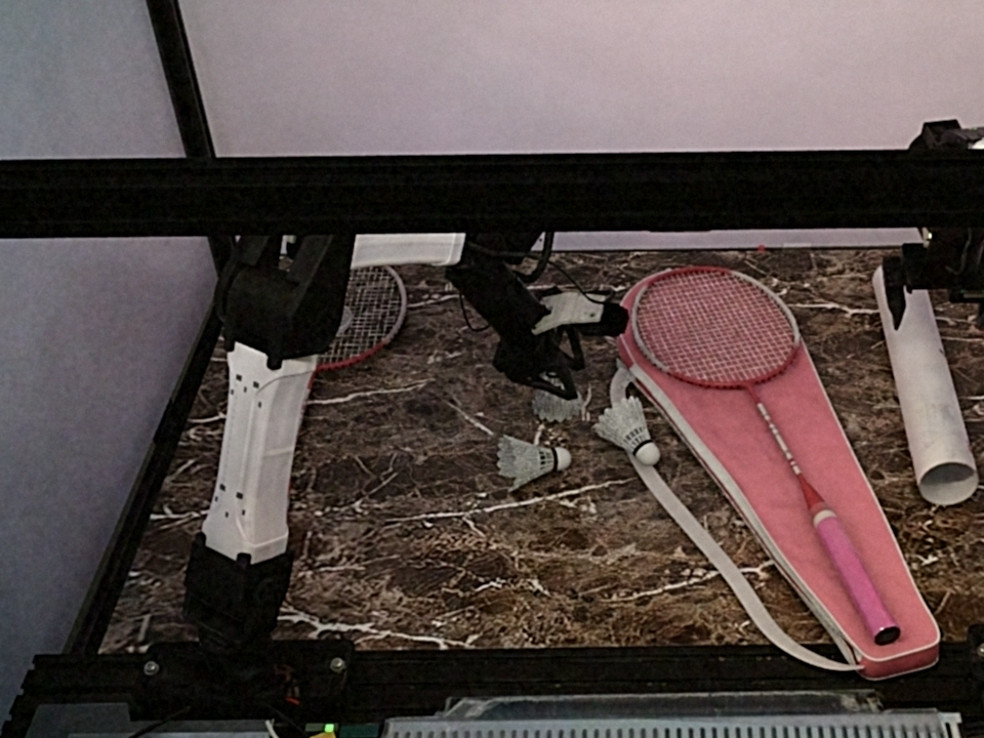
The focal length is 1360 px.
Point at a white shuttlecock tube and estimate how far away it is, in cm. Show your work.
Location: (927, 393)
Endpoints: (896, 389), (951, 376)
Size in the image = √((951 − 896)² + (389 − 376)²) = 57 px
True size ≈ 6.5 cm
Distance from the camera = focal length × true size / size in the image = 1360 × 6.5 / 57 = 155.1 cm
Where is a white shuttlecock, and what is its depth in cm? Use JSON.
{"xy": [650, 452], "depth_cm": 153.8}
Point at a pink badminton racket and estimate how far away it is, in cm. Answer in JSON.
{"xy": [876, 628], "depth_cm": 129.5}
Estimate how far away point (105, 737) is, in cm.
126.1
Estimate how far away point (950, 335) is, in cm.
174.5
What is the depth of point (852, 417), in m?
1.619
